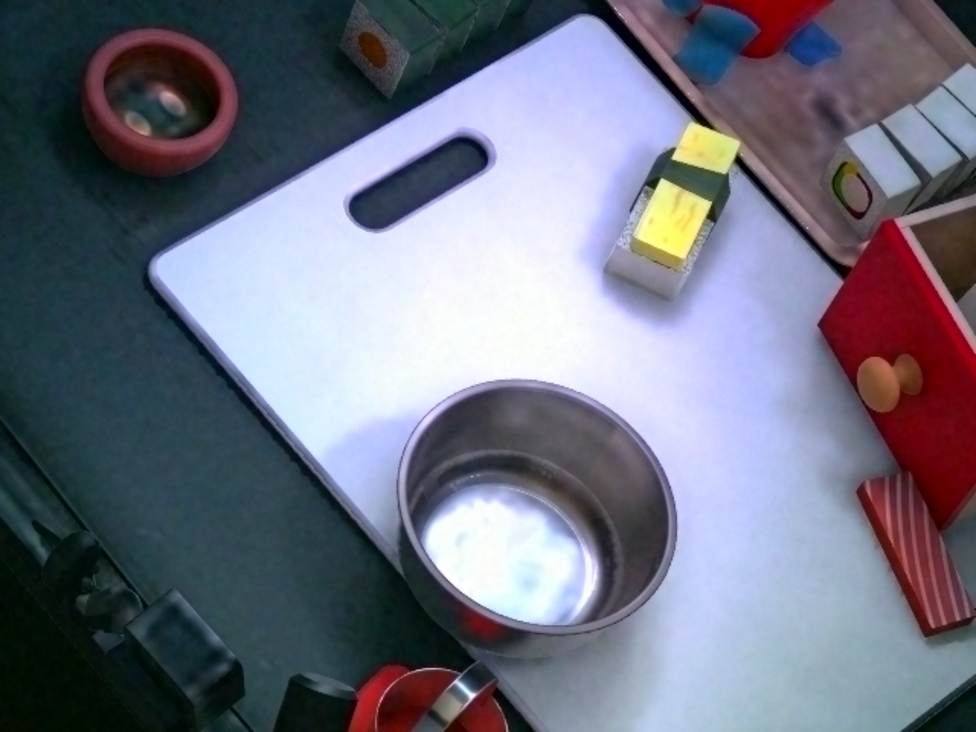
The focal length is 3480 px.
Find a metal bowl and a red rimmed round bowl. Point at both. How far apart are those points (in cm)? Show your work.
Metal bowl: pixel (593, 532), depth ≈ 150.1 cm
Red rimmed round bowl: pixel (177, 124), depth ≈ 155.4 cm
Difference across the image ≈ 25.8 cm
Depth difference = 155.4 - 150.1 = 5.3 cm
Distance = √(difference across the image² + depth difference²) = √(25.8² + 5.3²) = 26.3 cm
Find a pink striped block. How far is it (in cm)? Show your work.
Location: (903, 510)
Edge pixels: (880, 477), (952, 629)
Size in the image = √((952 - 880)² + (629 - 477)²) = 168 px
True size ≈ 7.7 cm
Depth = focal length × true size / size in the image = 3480 × 7.7 / 168 = 159.5 cm
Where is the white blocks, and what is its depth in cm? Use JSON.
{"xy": [880, 185], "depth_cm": 160.6}
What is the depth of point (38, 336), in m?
1.49
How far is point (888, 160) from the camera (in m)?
1.61
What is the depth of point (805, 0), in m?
1.62
